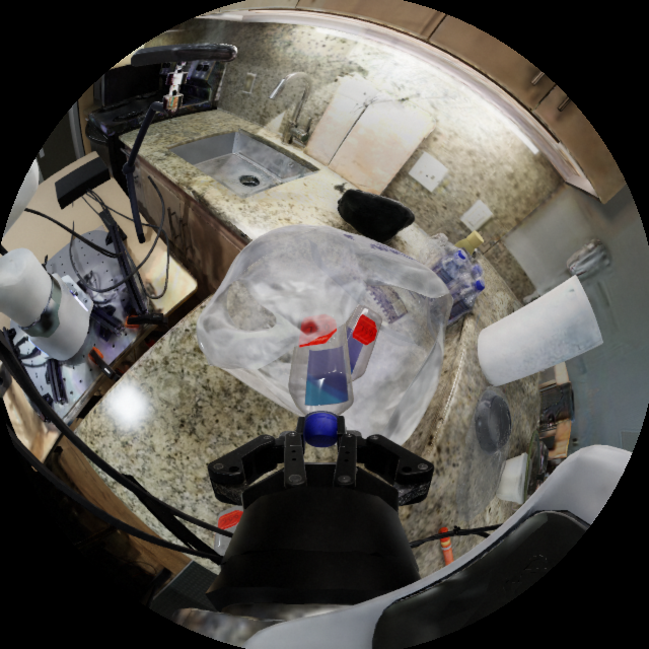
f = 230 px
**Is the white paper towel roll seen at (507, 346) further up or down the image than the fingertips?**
up

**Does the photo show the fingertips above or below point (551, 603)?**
above

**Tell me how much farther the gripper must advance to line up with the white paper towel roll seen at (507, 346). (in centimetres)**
17.0 cm

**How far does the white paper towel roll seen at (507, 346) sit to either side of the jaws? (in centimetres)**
right: 38.2 cm

